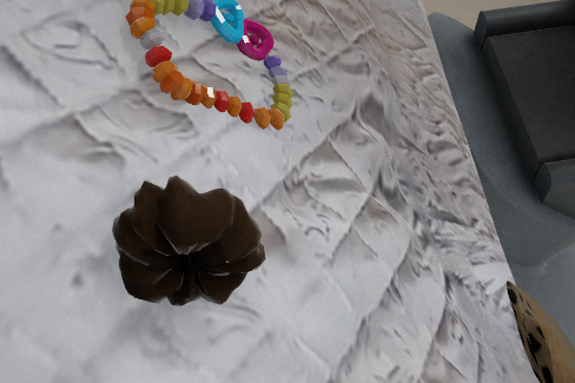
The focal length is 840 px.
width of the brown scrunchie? Approx. 40 mm
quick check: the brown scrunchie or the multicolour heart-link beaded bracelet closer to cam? The brown scrunchie
